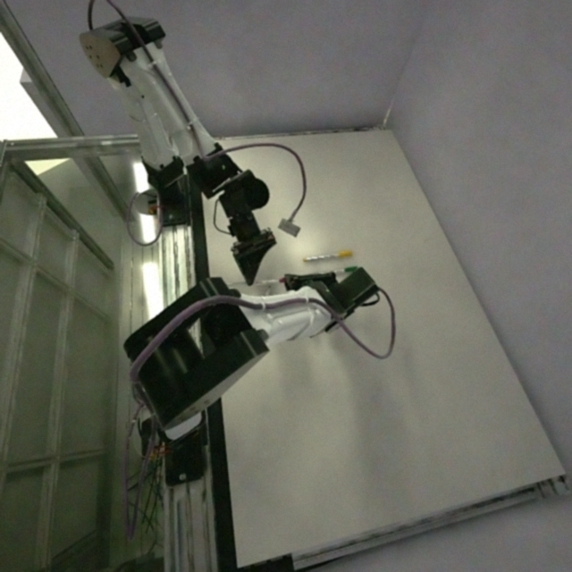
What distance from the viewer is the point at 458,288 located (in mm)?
809

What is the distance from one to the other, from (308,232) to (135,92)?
506mm

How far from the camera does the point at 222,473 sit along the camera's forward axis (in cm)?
59.8

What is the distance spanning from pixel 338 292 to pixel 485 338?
505 mm

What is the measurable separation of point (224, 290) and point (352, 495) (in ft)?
1.780

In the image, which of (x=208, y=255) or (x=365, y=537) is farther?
(x=208, y=255)

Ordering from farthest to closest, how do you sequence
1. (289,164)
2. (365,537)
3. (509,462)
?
(289,164)
(509,462)
(365,537)

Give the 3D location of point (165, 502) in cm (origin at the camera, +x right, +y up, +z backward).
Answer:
(-22.6, -40.8, -55.0)

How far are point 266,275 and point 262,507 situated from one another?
501 mm

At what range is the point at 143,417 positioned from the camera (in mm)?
963

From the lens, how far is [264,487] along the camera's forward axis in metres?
0.574

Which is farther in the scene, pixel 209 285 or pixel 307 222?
pixel 307 222

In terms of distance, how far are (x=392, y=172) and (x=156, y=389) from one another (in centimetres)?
98.8

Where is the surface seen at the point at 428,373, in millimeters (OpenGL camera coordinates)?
(341, -208, -699)

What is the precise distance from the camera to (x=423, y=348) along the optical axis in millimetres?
725

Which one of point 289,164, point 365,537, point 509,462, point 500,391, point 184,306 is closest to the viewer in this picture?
point 184,306

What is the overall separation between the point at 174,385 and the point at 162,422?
3.3cm

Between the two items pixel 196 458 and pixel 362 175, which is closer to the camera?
pixel 196 458

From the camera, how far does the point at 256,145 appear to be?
481 millimetres

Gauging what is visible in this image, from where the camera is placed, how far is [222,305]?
291 millimetres

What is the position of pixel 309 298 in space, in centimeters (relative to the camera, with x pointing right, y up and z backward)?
(3.1, -1.7, -38.2)

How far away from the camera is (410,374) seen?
2.279 feet

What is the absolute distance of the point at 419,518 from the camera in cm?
58.1
